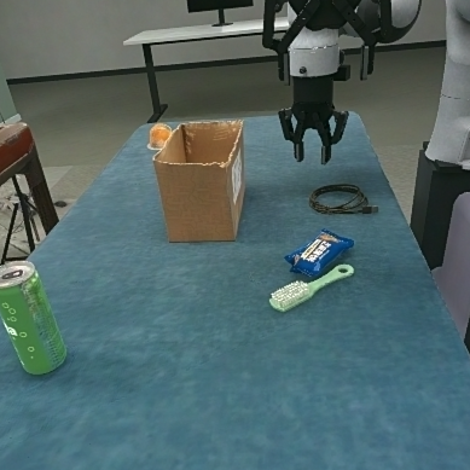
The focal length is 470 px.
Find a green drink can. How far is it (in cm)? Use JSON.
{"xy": [33, 335], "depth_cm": 57.3}
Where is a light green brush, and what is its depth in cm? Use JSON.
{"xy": [279, 302], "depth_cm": 67.3}
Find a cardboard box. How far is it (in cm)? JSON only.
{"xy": [213, 190], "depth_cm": 80.7}
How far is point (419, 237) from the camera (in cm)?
117.1
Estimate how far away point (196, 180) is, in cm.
80.0
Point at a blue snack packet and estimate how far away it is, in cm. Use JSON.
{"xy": [320, 248], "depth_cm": 74.8}
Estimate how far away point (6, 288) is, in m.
0.535
